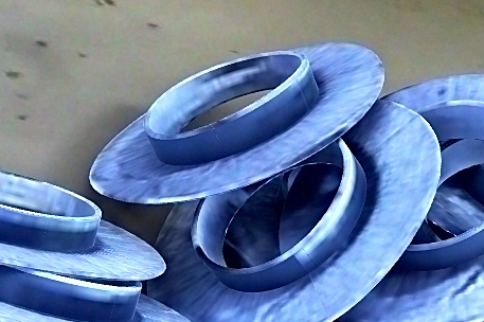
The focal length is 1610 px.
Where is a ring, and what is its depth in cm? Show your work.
Position in the image: (268, 139)
Edge pixels: (89, 177), (384, 70)
Size in pixels = √((384 - 89)² + (177 - 70)²) = 314 px
Actual size ≈ 12.6 cm
Distance from the camera = focal length × actual size / size in pixels = 1610 × 12.6 / 314 = 64.6 cm
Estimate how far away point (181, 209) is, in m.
0.663
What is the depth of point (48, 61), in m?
0.722
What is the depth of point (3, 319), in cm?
52.4
